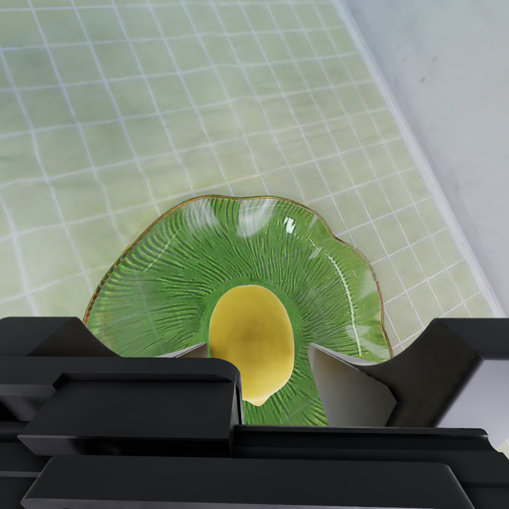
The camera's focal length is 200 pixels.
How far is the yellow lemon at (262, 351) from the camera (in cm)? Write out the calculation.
True size ≈ 7.0 cm
Edge pixels: (221, 296), (286, 383)
Apparent size = √((286 - 221)² + (383 - 296)²) = 109 px
Depth = focal length × true size / apparent size = 200 × 7.0 / 109 = 12.8 cm
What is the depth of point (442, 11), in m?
0.210
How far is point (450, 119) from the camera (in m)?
0.234
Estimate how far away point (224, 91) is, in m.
0.222
